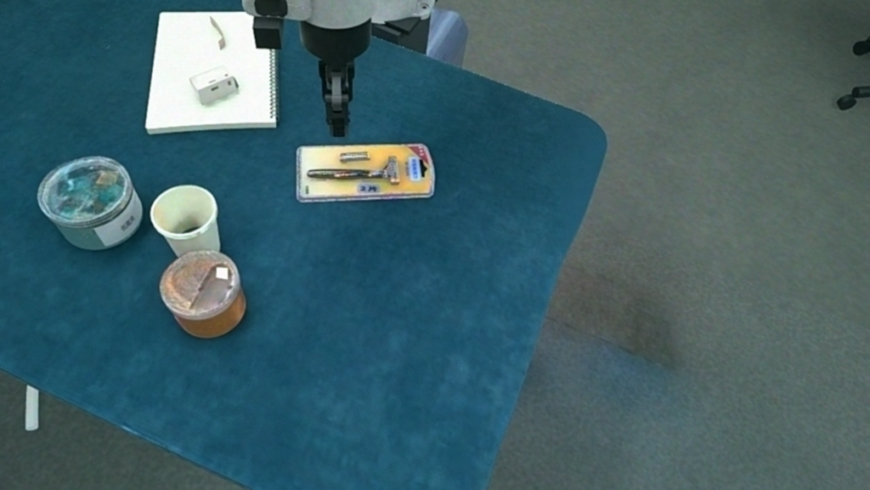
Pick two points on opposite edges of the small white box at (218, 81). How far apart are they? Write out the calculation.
Actual span ~ 6.4 cm
Opposite edges: (193, 92), (233, 76)
Span in the image = sqrt((233 - 193)**2 + (92 - 76)**2) = 43 px
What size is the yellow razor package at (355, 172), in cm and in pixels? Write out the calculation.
Actual span ~ 19.7 cm
Opposite edges: (296, 174), (433, 170)
Span in the image = sqrt((433 - 296)**2 + (174 - 170)**2) = 137 px
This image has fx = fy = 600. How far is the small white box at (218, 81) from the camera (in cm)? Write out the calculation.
Depth = focal length * actual span / span in the image = 600 * 6.4 / 43 = 89.3 cm
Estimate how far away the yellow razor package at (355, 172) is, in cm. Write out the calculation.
Depth = focal length * actual span / span in the image = 600 * 19.7 / 137 = 86.3 cm
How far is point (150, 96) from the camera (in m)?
0.897
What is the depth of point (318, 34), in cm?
60.4
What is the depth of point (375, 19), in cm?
104.7
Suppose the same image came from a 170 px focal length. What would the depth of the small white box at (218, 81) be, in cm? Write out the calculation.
Depth = focal length * actual span / span in the image = 170 * 6.4 / 43 = 25.3 cm
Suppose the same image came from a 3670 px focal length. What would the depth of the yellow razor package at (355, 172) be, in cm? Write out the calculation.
Depth = focal length * actual span / span in the image = 3670 * 19.7 / 137 = 527.7 cm
